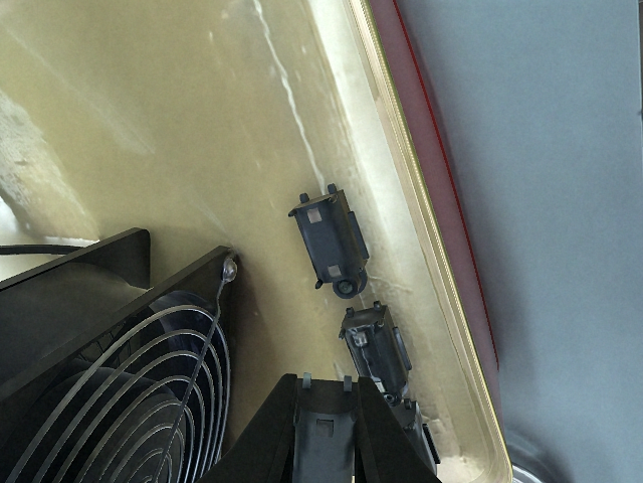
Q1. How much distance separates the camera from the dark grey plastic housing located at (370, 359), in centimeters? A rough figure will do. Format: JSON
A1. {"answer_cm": 15}

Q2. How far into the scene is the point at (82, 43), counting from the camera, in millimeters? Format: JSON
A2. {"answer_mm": 154}

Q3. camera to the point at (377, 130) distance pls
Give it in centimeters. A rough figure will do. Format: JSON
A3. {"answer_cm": 14}

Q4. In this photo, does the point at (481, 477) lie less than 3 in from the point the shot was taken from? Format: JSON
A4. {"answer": false}

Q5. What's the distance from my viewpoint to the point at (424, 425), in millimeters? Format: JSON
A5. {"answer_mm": 160}

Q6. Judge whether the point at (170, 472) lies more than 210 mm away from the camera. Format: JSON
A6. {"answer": false}

